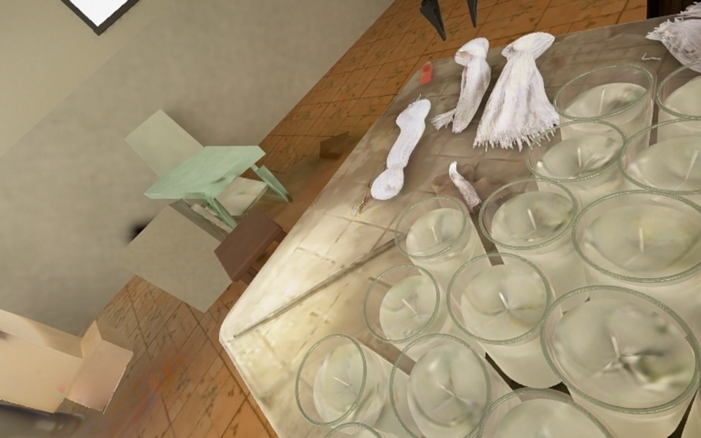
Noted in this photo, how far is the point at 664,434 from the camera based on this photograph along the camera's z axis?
0.804ft

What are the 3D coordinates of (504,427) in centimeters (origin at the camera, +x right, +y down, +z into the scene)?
(10.7, 14.5, 22.7)

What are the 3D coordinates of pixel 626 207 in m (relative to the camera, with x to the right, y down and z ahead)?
(0.225, -0.009, 0.266)

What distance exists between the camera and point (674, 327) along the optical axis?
210 millimetres

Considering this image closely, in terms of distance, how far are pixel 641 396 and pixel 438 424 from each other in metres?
0.132

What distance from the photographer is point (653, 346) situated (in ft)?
0.707

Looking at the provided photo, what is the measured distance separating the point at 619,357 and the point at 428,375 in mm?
136

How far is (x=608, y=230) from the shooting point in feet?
0.880

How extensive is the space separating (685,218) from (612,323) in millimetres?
95

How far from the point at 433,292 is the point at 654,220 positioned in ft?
0.604

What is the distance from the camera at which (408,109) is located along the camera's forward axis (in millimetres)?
736

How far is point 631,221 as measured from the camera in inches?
10.36

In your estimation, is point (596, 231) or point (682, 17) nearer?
point (596, 231)

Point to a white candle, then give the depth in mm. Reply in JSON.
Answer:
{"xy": [432, 376], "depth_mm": 279}

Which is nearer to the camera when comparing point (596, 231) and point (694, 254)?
point (694, 254)

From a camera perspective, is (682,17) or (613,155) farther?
(682,17)

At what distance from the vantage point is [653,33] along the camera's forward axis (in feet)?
1.619

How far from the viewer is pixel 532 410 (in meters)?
0.225
